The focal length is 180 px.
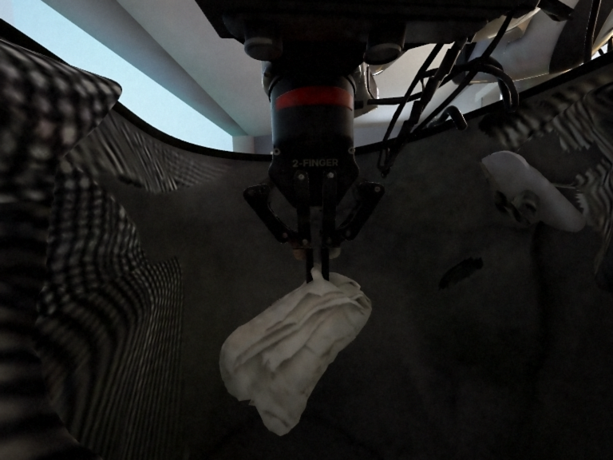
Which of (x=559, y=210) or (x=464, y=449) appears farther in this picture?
(x=464, y=449)

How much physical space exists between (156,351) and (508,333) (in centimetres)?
25.6

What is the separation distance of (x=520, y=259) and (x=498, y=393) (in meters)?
0.102

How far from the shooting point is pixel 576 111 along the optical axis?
0.301ft

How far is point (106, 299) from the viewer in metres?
0.102

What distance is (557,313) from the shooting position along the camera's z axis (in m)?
0.095

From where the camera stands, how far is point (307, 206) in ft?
0.521

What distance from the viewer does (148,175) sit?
0.148 meters

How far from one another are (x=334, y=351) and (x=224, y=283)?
199mm

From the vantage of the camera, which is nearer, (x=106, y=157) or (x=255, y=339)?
(x=106, y=157)

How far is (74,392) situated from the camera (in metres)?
0.086

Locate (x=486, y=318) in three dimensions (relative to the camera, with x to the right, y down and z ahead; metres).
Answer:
(0.109, 0.053, 0.110)

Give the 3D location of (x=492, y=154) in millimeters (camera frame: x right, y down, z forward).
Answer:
(134, -54, 131)

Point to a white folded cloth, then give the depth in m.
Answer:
[291, 342], 0.134 m

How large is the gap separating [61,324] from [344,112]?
202 mm

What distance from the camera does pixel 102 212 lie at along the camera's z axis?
102 mm

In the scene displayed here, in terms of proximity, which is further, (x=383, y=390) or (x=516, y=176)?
(x=383, y=390)

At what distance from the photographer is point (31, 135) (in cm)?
5.1
